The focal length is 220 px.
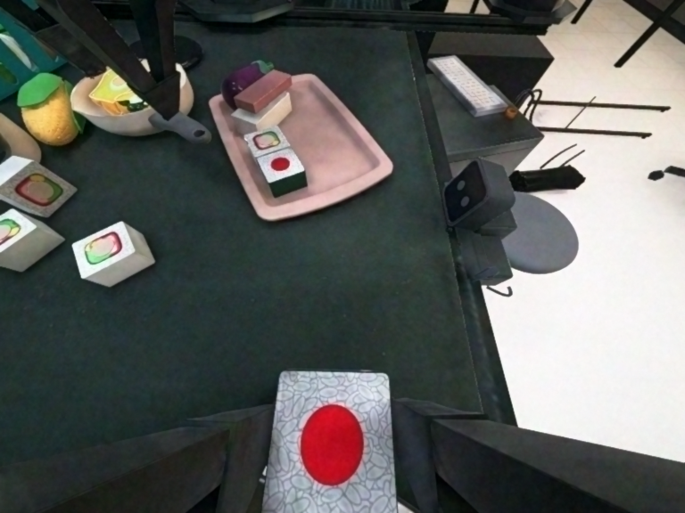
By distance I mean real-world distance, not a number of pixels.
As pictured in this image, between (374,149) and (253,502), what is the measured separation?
0.278 m

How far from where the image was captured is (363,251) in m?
0.195

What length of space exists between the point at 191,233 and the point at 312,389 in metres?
0.196

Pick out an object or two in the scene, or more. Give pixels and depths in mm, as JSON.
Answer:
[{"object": "small white block", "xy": [43, 198], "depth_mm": 197}]

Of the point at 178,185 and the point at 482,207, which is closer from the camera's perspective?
the point at 482,207

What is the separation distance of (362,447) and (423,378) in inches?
4.27

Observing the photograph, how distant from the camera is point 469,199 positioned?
0.593 feet

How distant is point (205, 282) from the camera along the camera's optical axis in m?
0.180

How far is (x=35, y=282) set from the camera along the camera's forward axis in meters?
0.177

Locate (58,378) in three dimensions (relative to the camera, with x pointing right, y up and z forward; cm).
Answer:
(-19.5, -8.4, 14.8)

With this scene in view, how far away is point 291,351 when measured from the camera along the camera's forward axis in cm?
15.8

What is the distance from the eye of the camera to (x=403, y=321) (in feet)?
0.556

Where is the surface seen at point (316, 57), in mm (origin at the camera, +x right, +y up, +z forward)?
(-42, 319, 346)

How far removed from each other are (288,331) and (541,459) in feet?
0.513

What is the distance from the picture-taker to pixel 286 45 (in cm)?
36.1

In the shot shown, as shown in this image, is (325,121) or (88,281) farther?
(325,121)

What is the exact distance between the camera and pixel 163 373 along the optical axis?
0.494 ft

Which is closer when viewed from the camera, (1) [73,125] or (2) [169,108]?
(2) [169,108]
